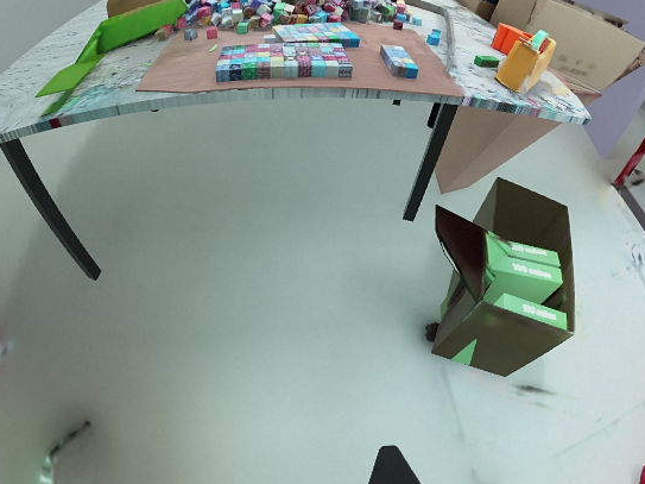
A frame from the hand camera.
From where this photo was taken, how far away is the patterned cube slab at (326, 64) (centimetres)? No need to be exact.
46
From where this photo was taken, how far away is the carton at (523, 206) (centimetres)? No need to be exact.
92
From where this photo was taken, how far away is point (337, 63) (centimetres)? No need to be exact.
47
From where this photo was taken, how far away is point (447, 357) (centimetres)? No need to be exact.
89
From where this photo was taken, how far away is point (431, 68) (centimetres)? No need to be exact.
54
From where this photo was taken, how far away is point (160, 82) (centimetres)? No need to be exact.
46
